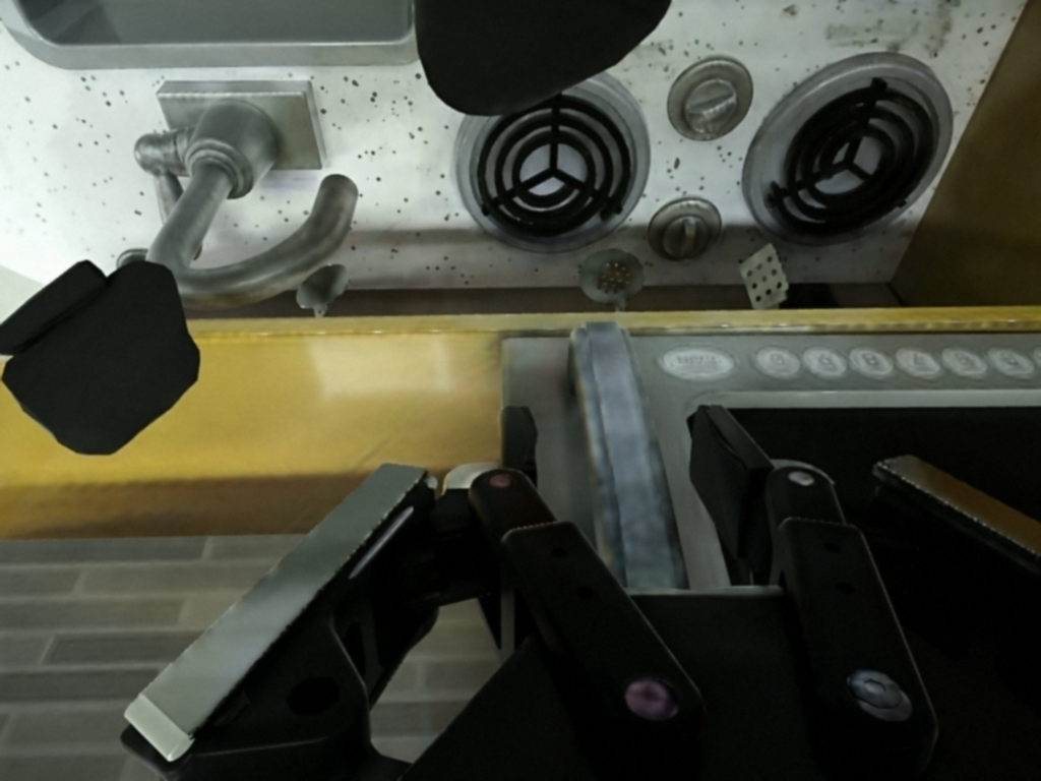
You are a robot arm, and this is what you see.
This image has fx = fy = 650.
Could you tell me the width of the hanging skimmer?
A) 0.04 meters
B) 0.08 meters
C) 0.16 meters
D) 0.02 meters
-> A
what's the real distance the tap lever at pixel (155,163) to the hanging ladle at pixel (313,298)
A) 0.12 meters
B) 0.22 meters
C) 0.06 meters
D) 0.43 meters
-> A
